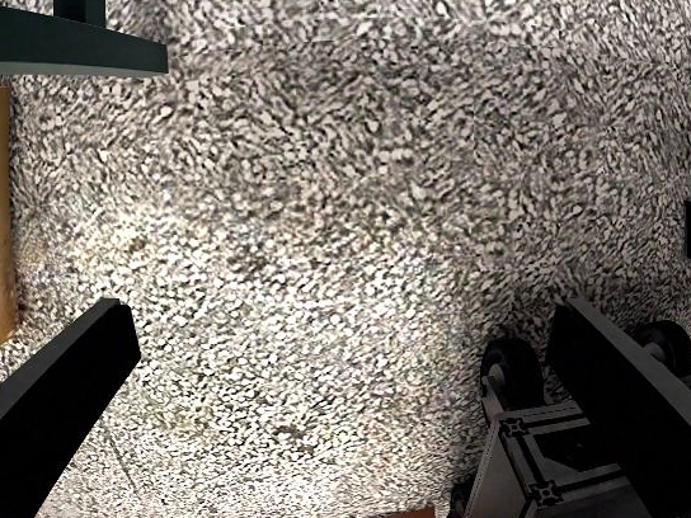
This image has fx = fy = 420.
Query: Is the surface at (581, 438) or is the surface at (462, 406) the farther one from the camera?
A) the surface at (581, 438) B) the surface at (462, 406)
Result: B
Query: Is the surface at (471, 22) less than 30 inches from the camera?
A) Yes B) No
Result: A
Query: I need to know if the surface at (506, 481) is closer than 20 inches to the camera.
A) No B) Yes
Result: B
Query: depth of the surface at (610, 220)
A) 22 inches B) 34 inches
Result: A
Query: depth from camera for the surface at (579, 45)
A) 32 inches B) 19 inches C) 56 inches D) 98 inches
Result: B
